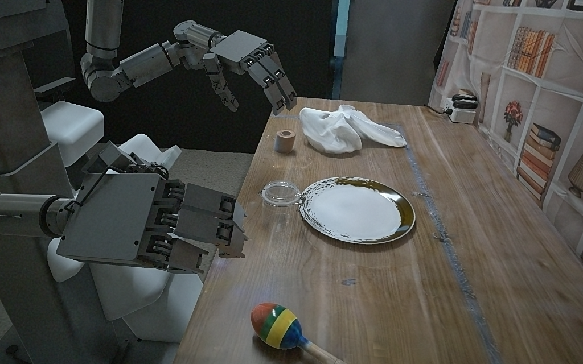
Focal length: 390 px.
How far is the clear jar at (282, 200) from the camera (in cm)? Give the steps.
Physical span ≈ 11.3 cm
Edge pixels: (279, 179), (287, 232)
Apparent span = √((287 - 279)² + (232 - 179)²) = 54 px
Distance from the camera = focal length · physical span / apparent span = 390 · 11.3 / 54 = 81.6 cm
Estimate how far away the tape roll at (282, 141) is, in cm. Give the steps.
Physical span ≈ 7.2 cm
Edge pixels: (281, 153), (287, 129)
Apparent span = √((287 - 281)² + (153 - 129)²) = 25 px
Distance from the camera = focal length · physical span / apparent span = 390 · 7.2 / 25 = 112.3 cm
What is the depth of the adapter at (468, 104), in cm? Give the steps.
Physical span ≈ 8.6 cm
Edge pixels: (453, 103), (478, 105)
Apparent span = √((478 - 453)² + (105 - 103)²) = 25 px
Distance from the camera = focal length · physical span / apparent span = 390 · 8.6 / 25 = 134.2 cm
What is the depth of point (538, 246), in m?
0.810
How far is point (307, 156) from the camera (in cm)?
111.8
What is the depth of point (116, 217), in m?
0.404
